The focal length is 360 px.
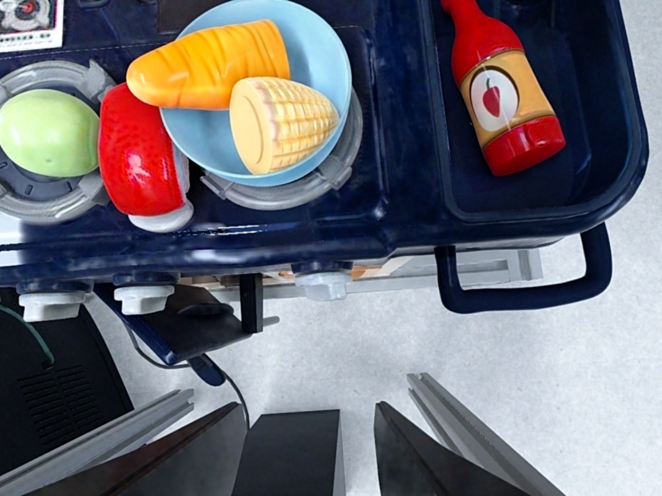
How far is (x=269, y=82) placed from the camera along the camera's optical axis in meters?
0.122

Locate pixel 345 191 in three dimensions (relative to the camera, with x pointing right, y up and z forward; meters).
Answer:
(0.007, 0.026, 0.162)

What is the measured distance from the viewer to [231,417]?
0.086 meters

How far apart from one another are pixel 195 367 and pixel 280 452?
0.285 m

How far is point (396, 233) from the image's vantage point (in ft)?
0.528

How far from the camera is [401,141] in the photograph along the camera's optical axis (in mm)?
167

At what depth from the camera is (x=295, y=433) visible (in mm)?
531

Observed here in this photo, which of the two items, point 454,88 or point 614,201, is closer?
point 614,201

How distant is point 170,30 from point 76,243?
11.3cm

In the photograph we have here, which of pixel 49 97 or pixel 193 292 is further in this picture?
pixel 193 292

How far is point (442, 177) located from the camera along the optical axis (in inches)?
6.33

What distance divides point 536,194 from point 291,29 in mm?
141

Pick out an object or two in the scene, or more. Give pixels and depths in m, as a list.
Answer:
- light green round fruit toy (48,139): 0.132 m
- red sauce bottle (501,106): 0.160 m
- carrot (214,54): 0.126 m
- knob (326,292): 0.168 m

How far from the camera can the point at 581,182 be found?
7.20 inches

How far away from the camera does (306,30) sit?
0.478 ft

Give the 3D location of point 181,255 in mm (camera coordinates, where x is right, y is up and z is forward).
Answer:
(-67, -3, 164)

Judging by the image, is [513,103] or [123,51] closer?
[513,103]

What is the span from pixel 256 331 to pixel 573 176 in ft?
0.926
